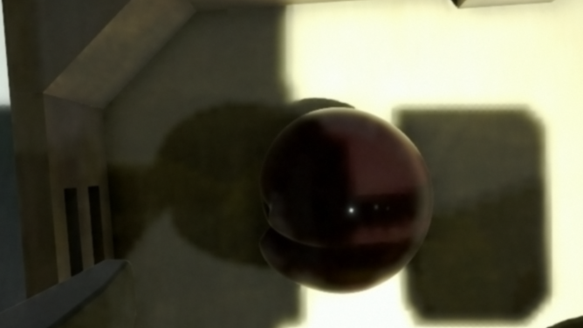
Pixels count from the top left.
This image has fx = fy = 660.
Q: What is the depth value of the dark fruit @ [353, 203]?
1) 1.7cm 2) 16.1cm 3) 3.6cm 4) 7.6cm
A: 2
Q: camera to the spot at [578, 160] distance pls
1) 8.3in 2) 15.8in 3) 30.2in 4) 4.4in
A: 1
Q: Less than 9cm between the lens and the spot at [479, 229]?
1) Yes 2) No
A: 2
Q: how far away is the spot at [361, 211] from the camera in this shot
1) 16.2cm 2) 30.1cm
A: 1
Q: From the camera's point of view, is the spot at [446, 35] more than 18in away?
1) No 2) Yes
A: 1
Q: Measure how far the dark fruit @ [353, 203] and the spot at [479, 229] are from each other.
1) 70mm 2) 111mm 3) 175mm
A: 1
